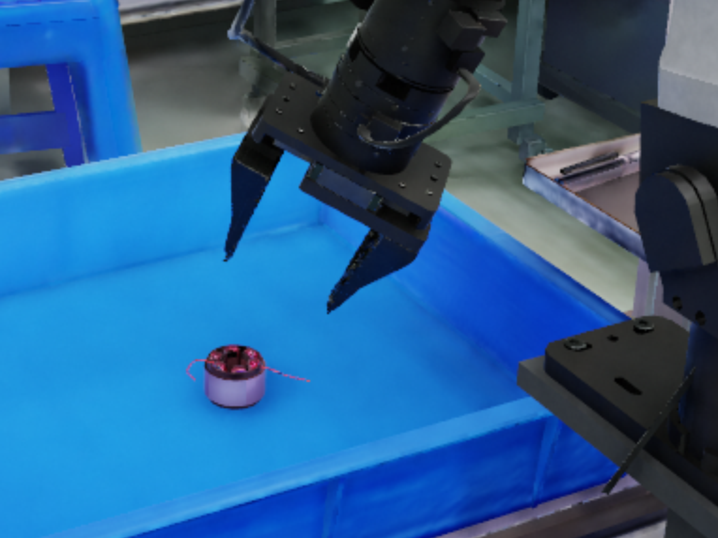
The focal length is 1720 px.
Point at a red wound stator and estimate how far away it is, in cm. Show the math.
Position in the image: (245, 367)
Endpoints: (209, 353), (260, 400)
Apparent size = sqrt((260 - 209)**2 + (400 - 353)**2) = 69 px
Real size ~ 4.0 cm
Depth = focal length * real size / apparent size = 1720 * 4.0 / 69 = 99.7 cm
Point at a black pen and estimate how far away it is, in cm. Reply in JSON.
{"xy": [608, 172], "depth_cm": 97.8}
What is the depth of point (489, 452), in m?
0.87
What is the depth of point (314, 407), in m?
0.99
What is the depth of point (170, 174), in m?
1.14
